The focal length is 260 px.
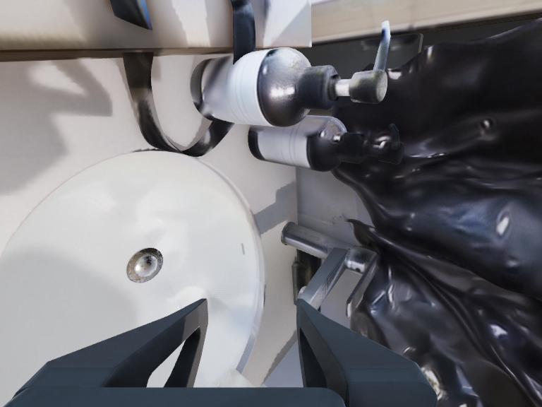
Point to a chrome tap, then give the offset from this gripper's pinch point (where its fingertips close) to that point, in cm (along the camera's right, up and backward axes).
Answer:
[312, 241], offset (7.5, -0.4, -27.5)

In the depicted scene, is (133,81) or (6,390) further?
(6,390)

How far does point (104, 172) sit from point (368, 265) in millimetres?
341

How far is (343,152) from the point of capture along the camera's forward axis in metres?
0.269

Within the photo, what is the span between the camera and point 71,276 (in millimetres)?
334

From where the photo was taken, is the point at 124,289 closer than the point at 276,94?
No

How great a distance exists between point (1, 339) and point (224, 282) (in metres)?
0.294

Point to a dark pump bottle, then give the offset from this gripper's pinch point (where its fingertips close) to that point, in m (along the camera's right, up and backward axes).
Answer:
(267, 82), offset (0.007, 0.144, -0.060)

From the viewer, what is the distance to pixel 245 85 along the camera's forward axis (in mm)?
208

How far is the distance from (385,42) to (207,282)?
1.482 ft

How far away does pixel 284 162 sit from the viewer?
0.315 m

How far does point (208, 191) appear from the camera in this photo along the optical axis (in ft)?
1.240

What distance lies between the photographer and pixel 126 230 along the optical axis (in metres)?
0.389

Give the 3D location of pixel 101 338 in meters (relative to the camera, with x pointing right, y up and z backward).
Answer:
(-0.244, -0.195, -0.380)

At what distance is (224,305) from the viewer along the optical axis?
492 mm

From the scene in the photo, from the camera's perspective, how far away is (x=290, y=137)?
28.8 centimetres

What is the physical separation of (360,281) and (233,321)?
0.888 ft

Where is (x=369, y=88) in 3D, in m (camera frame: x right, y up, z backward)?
(0.063, 0.073, -0.169)

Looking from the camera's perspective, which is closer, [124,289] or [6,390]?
[6,390]
